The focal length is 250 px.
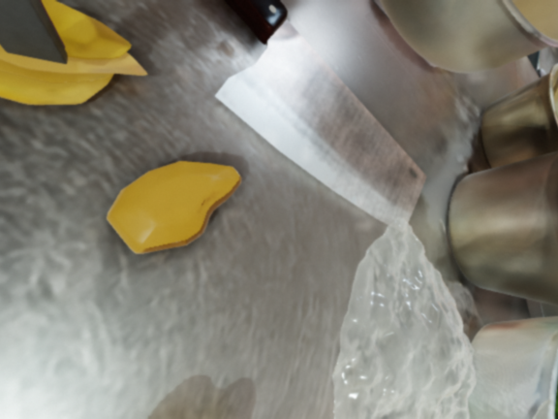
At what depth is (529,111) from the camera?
237 millimetres

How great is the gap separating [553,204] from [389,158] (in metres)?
0.127

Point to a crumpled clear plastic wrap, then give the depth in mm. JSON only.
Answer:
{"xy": [401, 353], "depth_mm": 172}

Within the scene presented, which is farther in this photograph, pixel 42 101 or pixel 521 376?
pixel 521 376

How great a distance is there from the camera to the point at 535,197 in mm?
173

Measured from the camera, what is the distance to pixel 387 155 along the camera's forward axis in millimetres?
212

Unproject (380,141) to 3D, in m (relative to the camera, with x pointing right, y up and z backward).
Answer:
(0.092, 0.062, -0.210)

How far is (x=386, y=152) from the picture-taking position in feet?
0.694

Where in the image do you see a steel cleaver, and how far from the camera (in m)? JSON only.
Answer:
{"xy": [368, 157], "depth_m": 0.202}

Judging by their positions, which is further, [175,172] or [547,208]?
[547,208]

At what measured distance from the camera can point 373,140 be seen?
0.678 feet

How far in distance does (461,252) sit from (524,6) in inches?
10.51

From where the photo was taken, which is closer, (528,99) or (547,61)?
(528,99)

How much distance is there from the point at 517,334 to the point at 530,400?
0.185ft

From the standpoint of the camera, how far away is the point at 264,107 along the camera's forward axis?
6.65 inches

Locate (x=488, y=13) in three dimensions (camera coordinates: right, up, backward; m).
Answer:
(0.139, 0.130, -0.145)

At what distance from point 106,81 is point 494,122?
382mm

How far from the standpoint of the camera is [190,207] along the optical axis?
13.2 centimetres

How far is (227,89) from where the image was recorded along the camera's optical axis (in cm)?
16.0
